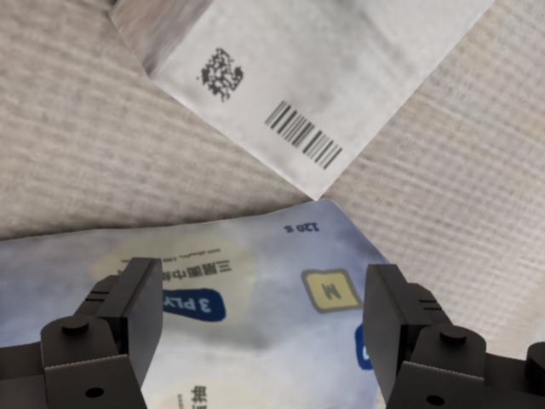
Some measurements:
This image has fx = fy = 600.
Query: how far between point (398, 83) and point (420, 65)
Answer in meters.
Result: 0.010
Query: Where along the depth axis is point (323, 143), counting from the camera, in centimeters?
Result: 22.6
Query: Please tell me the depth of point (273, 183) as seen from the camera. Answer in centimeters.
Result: 34.9
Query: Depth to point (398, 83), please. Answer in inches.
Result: 8.9
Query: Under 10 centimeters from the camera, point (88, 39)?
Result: No.
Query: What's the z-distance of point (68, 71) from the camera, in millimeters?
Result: 277
